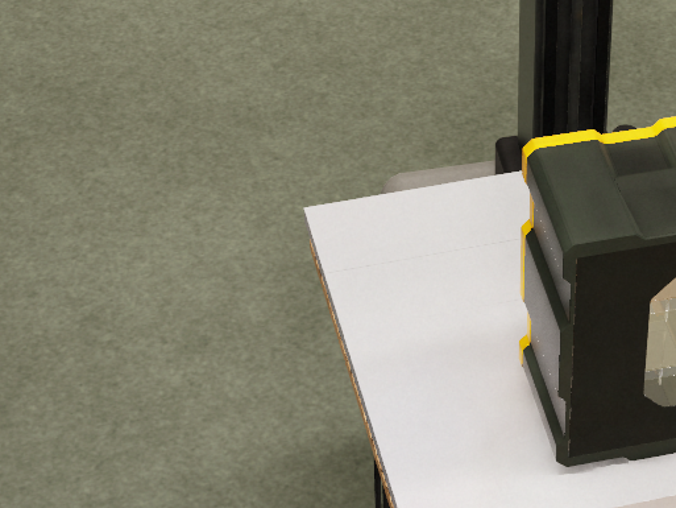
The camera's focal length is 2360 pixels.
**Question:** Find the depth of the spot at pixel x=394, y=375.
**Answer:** Roughly 2.44 m.

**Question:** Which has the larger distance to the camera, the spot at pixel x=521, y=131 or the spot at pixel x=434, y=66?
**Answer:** The farther one is the spot at pixel x=434, y=66.

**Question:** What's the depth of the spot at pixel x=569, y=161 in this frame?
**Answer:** Depth: 2.20 m.

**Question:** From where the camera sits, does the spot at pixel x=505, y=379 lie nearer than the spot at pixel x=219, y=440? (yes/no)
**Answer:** yes

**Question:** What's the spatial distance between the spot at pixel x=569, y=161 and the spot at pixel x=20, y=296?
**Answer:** Somewhere around 1.44 m.

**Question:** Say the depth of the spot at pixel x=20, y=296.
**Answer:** Its depth is about 3.46 m.

